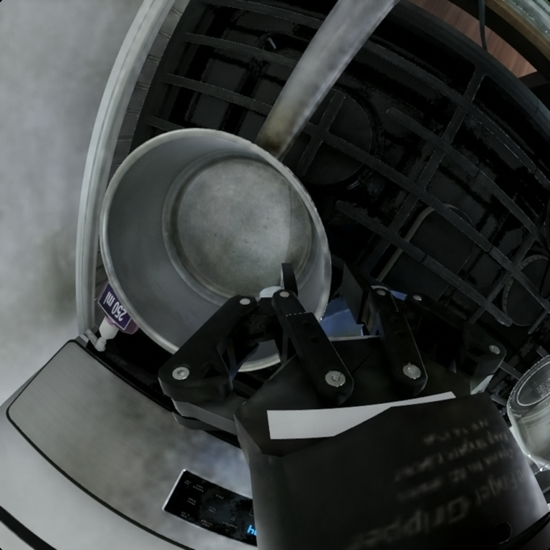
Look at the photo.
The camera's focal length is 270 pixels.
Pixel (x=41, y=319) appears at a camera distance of 32.3 centimetres.
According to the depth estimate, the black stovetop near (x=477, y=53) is 13.4 centimetres from the camera.
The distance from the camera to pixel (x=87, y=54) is 17.3 centimetres.
